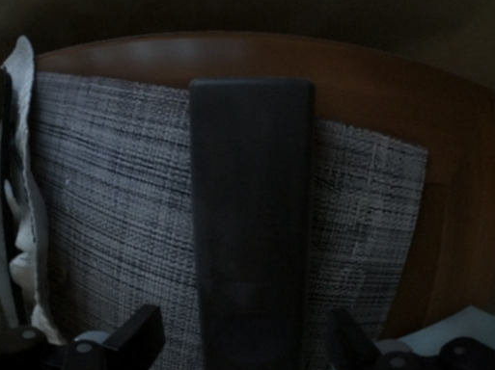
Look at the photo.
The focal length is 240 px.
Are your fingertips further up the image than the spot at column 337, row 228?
No
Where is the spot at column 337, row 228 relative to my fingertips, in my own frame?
Right 0.044 metres, up 0.042 metres, forward 0.013 metres
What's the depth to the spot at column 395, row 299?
0.104 metres
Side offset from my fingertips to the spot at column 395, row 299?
Right 0.085 metres
